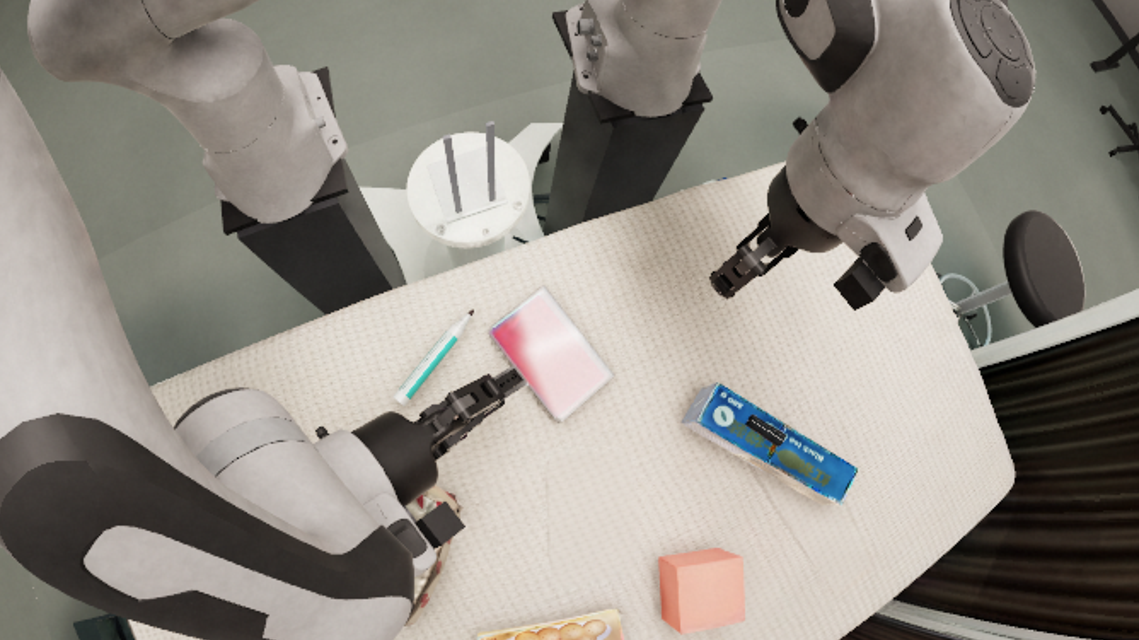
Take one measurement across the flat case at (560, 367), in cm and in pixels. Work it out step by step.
Actual size ≈ 12.7 cm
Endpoints: (513, 307), (587, 401)
Size in the image = √((587 - 513)² + (401 - 307)²) = 120 px
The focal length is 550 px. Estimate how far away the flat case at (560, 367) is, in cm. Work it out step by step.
Distance = focal length · actual size / size in the image = 550 · 12.7 / 120 = 58.2 cm
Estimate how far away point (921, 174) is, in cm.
26.7
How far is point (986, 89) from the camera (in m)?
0.205
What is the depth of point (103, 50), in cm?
25.5
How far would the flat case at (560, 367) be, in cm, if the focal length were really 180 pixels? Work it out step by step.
Distance = focal length · actual size / size in the image = 180 · 12.7 / 120 = 19.1 cm
